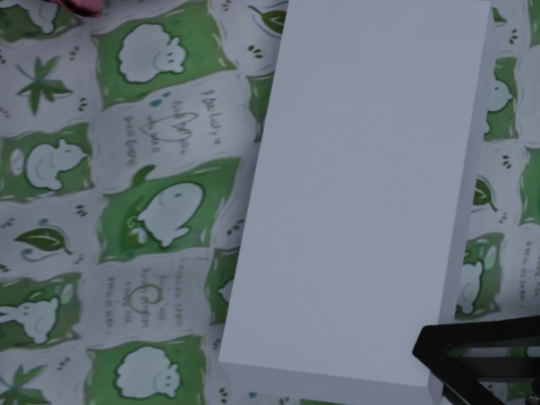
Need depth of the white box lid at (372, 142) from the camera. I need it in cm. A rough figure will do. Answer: I'd say 118cm.
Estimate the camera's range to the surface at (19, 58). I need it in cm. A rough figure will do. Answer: Somewhere near 139cm.
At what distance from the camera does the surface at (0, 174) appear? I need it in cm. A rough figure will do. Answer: Estimated at 136cm.
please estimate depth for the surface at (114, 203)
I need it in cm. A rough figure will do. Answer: Its depth is about 135cm.
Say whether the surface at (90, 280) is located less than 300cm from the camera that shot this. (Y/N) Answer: Y
